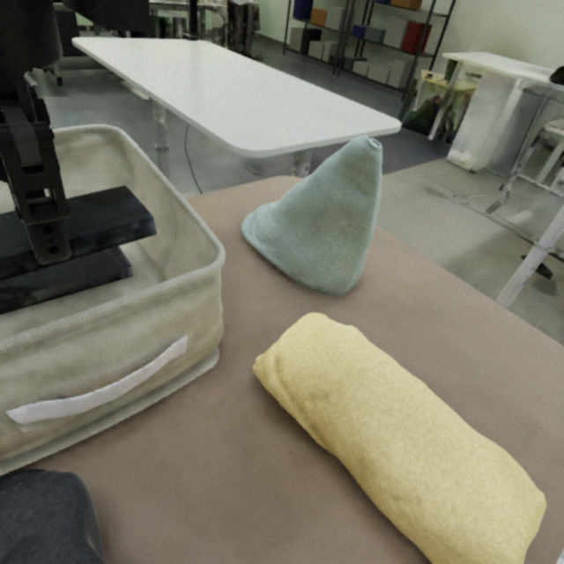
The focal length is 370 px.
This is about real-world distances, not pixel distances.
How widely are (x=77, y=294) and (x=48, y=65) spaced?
26.0 cm

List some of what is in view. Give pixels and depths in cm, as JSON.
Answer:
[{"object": "yellow rolled towel", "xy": [479, 509], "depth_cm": 23.1}, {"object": "pale teal folded towel", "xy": [320, 255], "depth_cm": 43.4}]

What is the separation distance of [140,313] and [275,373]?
122 mm

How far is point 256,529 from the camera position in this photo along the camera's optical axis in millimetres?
270

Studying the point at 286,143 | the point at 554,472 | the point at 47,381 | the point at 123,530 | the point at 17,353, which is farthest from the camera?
the point at 286,143

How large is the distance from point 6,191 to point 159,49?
1293 mm

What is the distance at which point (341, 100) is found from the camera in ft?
3.924

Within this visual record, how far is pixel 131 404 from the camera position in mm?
326

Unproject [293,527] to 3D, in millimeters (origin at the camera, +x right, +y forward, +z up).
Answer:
(9, 274, -181)

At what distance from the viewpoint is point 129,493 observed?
277 millimetres

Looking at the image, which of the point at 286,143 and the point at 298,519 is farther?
the point at 286,143

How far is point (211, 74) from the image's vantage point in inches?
49.03

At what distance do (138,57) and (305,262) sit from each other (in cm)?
125.4

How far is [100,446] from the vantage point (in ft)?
0.984

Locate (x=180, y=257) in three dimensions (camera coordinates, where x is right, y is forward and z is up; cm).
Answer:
(-11.5, 42.0, 2.7)

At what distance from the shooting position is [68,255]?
270 mm

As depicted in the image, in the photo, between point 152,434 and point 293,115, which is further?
point 293,115

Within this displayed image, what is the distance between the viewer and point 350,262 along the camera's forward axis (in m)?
0.428
